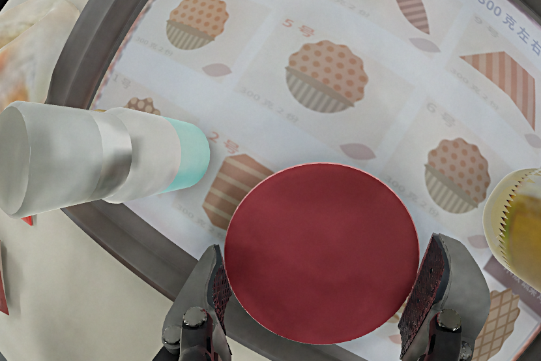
how far is the dark tray @ <91, 39> off the gripper centerline, left or right?
[a] 14.9 centimetres to the left [b] 14.9 centimetres to the right
Answer: [a]
I need the approach-axis distance from the fingertips to the dark tray @ <91, 39>.
[a] 5.6 centimetres [b] 9.1 centimetres
Answer: [a]
